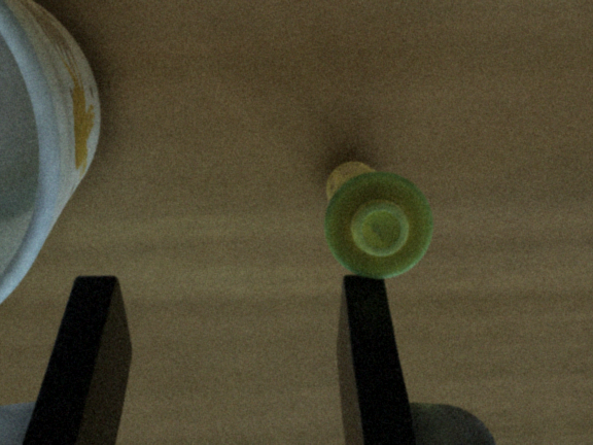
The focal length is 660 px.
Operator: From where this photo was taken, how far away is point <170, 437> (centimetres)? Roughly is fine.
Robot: 25
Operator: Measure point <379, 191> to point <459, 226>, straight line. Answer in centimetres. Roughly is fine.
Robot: 13
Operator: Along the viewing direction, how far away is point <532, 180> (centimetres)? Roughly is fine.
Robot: 24
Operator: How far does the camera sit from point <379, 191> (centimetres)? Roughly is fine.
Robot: 11
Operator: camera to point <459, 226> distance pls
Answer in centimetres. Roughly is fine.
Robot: 24
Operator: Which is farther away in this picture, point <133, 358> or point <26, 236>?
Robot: point <133, 358>
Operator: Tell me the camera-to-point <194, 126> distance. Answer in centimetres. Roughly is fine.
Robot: 22
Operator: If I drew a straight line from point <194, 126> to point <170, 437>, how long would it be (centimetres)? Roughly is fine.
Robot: 12
